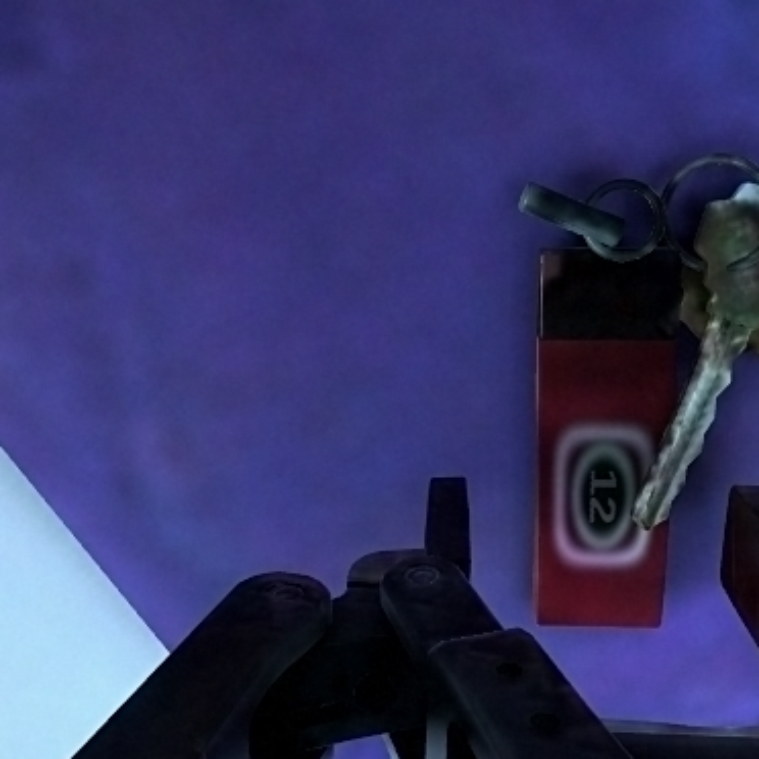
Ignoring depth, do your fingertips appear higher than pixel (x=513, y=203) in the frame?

No

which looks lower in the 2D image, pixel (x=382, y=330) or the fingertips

The fingertips

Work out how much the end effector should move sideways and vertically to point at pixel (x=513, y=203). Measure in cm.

Left: 1.5 cm, then up: 5.9 cm

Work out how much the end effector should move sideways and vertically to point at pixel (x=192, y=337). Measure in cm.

Left: 8.3 cm, then up: 3.0 cm

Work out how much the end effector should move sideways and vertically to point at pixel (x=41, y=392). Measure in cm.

Left: 11.8 cm, then up: 1.8 cm

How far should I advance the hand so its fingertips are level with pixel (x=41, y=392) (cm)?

2.4 cm

